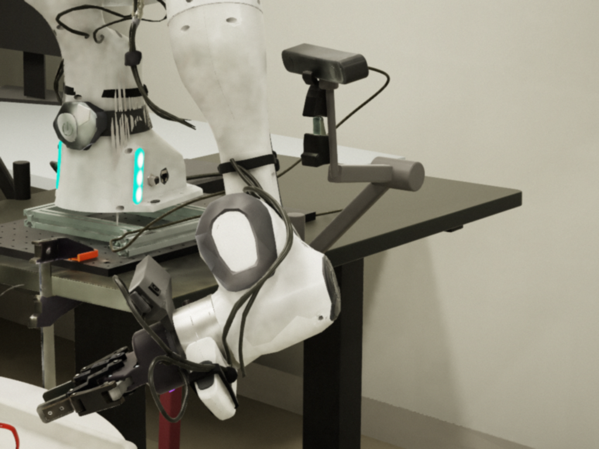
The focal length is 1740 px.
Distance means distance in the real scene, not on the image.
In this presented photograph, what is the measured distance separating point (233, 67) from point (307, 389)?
1.191 meters

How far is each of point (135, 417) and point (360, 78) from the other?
772 mm

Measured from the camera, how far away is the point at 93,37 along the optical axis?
7.534 feet

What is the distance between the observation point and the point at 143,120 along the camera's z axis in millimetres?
2417

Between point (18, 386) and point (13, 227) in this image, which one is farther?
point (13, 227)

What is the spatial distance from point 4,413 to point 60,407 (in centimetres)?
25.0

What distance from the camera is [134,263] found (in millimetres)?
2311

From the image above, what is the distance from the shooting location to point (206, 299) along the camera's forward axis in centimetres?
189.3

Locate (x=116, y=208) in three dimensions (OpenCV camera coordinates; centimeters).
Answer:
(-25.2, -2.2, 239.6)

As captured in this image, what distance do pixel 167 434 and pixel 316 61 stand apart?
1681 millimetres

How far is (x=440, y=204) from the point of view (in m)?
2.751

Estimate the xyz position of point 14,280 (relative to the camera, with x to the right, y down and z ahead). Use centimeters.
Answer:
(-38.2, 7.5, 232.4)

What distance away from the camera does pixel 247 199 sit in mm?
1894

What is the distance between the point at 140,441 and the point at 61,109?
52.1 cm

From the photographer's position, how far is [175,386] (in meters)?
1.902

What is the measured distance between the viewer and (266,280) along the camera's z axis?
1870mm

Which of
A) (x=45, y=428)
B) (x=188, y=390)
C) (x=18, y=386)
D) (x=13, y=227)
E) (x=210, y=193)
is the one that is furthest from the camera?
(x=210, y=193)

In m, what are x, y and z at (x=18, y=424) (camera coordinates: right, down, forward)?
(-0.341, 0.243, 2.107)

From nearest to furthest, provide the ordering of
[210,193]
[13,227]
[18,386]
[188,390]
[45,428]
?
[188,390] < [45,428] < [18,386] < [13,227] < [210,193]

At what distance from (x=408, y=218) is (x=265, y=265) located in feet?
2.656

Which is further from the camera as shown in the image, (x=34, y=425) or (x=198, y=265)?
(x=198, y=265)

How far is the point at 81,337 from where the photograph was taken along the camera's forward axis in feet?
8.312

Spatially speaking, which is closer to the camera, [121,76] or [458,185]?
[121,76]
